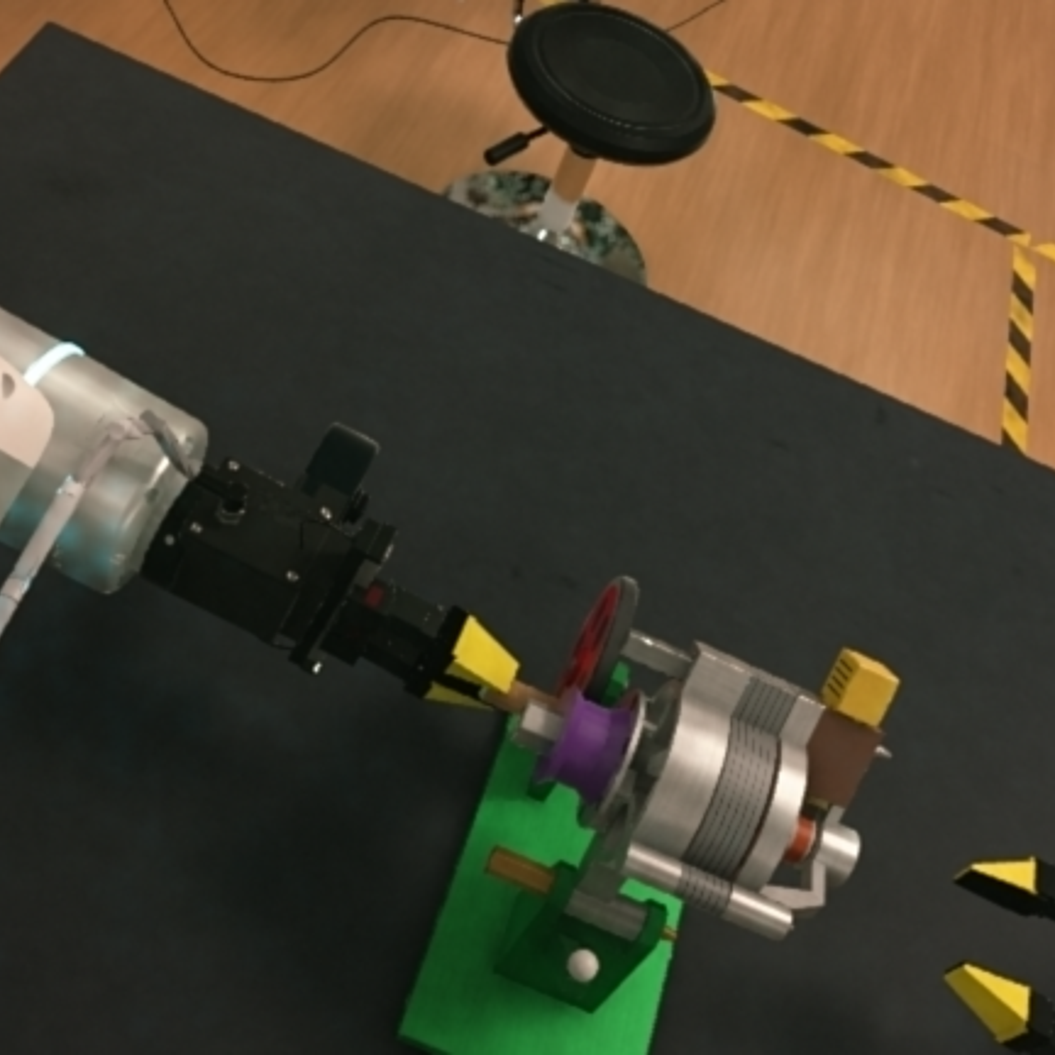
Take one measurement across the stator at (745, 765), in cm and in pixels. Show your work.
Physical size ≈ 11.3 cm
Endpoints: (697, 908), (776, 677)
Size in the image = √((776 − 697)² + (908 − 677)²) = 244 px
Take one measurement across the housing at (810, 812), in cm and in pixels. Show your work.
Physical size ≈ 10.9 cm
Endpoints: (771, 937), (841, 713)
Size in the image = √((841 − 771)² + (937 − 713)²) = 235 px
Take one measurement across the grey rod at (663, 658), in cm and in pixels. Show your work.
Physical size ≈ 3.5 cm
Endpoints: (622, 639), (688, 669)
Size in the image = √((688 − 622)² + (669 − 639)²) = 72 px
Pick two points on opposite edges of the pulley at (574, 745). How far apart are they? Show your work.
Physical size ≈ 5.8 cm
Endpoints: (515, 723), (627, 765)
Size in the image = √((627 − 515)² + (765 − 723)²) = 120 px
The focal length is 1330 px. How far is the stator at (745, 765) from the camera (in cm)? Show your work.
Distance from the camera = focal length × physical size ÷ size in the image = 1330 × 11.3 ÷ 244 = 61.6 cm
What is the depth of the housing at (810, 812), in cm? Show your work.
Distance from the camera = focal length × physical size ÷ size in the image = 1330 × 10.9 ÷ 235 = 61.7 cm
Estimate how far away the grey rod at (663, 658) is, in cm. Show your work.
Distance from the camera = focal length × physical size ÷ size in the image = 1330 × 3.5 ÷ 72 = 64.7 cm
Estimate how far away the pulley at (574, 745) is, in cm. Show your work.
Distance from the camera = focal length × physical size ÷ size in the image = 1330 × 5.8 ÷ 120 = 64.3 cm
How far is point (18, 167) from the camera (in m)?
0.94
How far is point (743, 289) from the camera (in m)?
2.32
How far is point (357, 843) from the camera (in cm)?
75.1
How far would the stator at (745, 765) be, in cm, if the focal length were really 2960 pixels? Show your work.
Distance from the camera = focal length × physical size ÷ size in the image = 2960 × 11.3 ÷ 244 = 137.1 cm
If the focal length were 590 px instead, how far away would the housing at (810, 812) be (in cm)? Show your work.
Distance from the camera = focal length × physical size ÷ size in the image = 590 × 10.9 ÷ 235 = 27.4 cm
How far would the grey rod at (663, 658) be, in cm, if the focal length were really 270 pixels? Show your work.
Distance from the camera = focal length × physical size ÷ size in the image = 270 × 3.5 ÷ 72 = 13.1 cm
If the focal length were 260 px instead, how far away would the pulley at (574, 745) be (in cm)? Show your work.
Distance from the camera = focal length × physical size ÷ size in the image = 260 × 5.8 ÷ 120 = 12.6 cm
